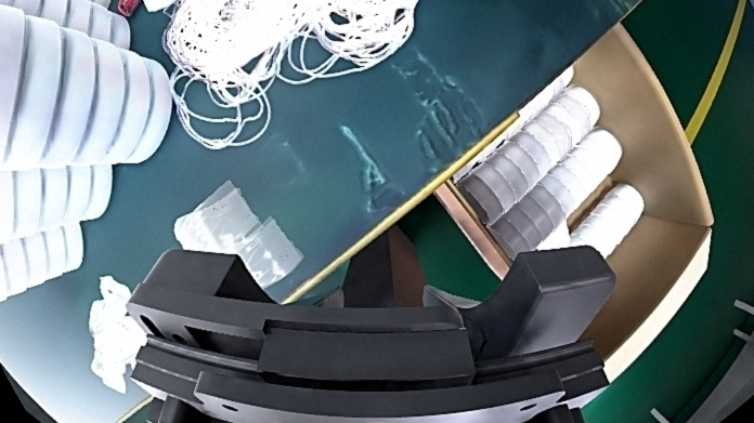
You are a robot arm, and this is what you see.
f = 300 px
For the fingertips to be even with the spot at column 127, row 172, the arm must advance 0.12 m.
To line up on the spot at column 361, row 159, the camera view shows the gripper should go up.
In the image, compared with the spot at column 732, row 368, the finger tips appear higher.
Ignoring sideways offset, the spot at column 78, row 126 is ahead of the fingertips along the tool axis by 0.03 m.
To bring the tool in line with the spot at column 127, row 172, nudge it left.
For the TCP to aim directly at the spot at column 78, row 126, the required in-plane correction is 0.22 m to the left and 0.10 m up.
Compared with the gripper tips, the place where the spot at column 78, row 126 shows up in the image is higher.
